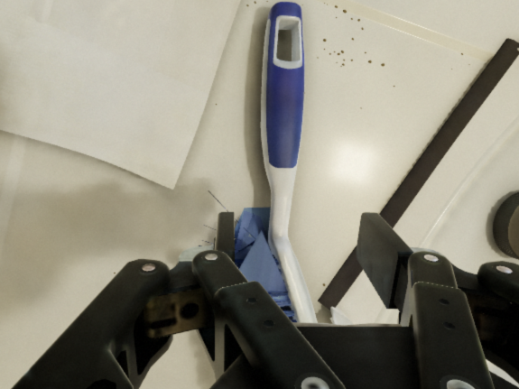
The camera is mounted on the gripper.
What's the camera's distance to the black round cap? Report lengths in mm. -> 273 millimeters.
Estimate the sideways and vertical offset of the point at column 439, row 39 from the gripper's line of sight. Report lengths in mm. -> Right 114 millimeters; up 80 millimeters.
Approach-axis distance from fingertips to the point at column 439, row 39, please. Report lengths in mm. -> 134 millimeters.
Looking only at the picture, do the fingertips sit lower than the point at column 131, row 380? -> No.
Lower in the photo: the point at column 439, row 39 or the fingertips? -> The fingertips.
